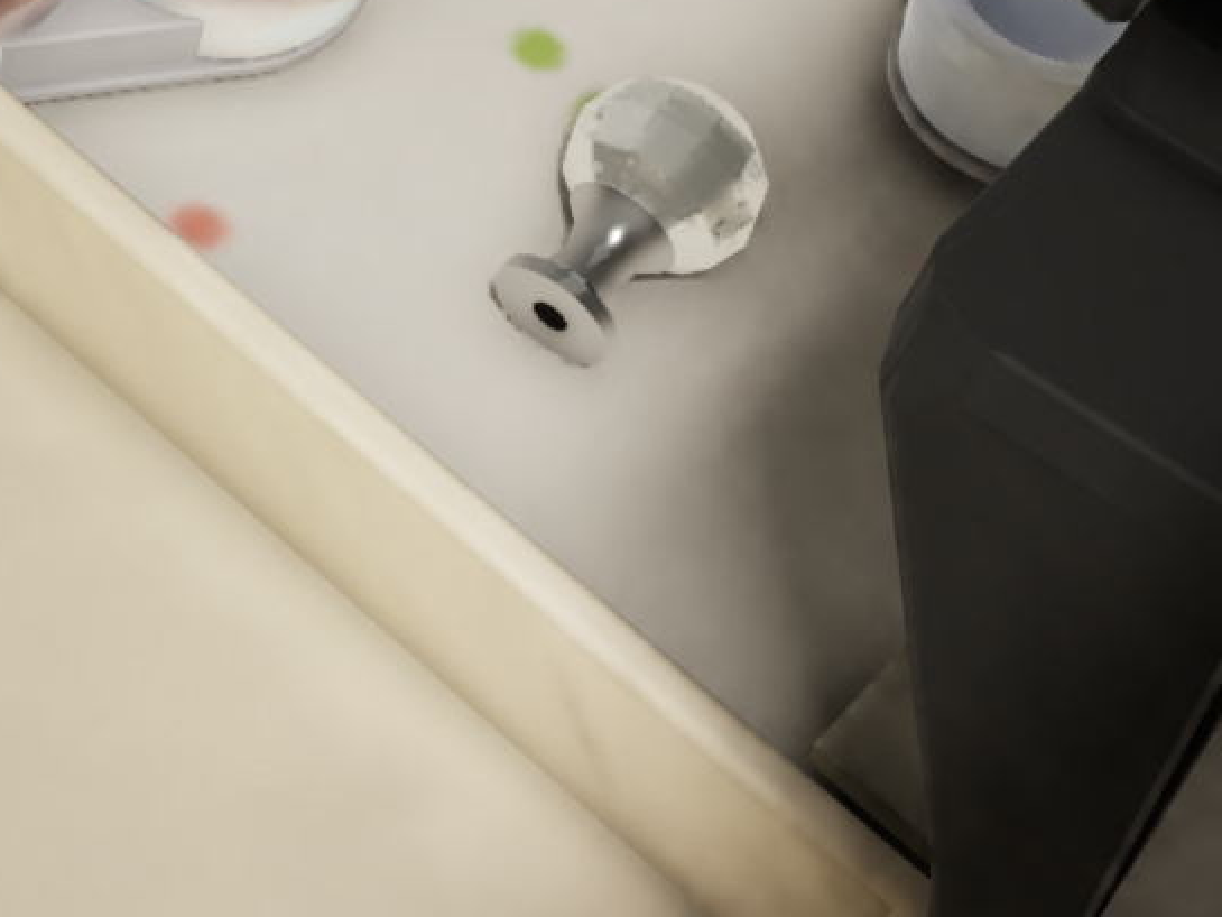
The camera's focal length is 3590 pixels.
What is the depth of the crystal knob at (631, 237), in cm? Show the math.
Real size: about 2.6 cm
Edge pixels: (569, 360), (708, 89)
Size in the image = sqrt((708 - 569)^2 + (360 - 89)^2) = 305 px
Depth = focal length * real size / size in the image = 3590 * 2.6 / 305 = 30.6 cm
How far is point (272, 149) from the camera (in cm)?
32.3
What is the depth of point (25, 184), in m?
0.291
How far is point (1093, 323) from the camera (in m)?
0.162
